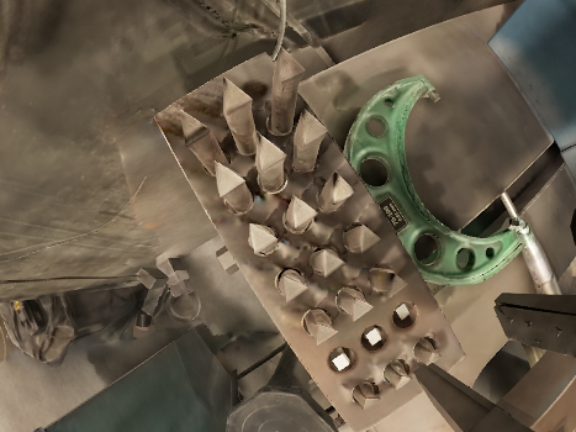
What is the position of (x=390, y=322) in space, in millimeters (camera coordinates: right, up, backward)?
(44, -46, -121)

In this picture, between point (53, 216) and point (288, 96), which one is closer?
point (288, 96)

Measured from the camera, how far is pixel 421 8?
377mm

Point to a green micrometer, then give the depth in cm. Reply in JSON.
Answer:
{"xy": [402, 206], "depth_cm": 17.5}

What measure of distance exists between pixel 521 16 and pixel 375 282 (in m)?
0.24

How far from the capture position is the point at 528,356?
28.0 cm

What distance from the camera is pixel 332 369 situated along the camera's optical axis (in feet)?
0.39

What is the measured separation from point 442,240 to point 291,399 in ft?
2.23

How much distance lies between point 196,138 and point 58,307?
0.97 metres

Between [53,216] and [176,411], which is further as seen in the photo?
[176,411]

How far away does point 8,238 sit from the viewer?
1.032 feet

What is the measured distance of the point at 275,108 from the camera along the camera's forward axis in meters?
0.11

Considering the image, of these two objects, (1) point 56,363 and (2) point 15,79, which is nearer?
(2) point 15,79

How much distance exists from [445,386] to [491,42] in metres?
0.28

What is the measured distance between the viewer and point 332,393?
0.381 feet

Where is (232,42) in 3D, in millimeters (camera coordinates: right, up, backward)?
(-61, 187, -288)

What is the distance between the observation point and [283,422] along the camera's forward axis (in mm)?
662

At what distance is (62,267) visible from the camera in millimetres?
530
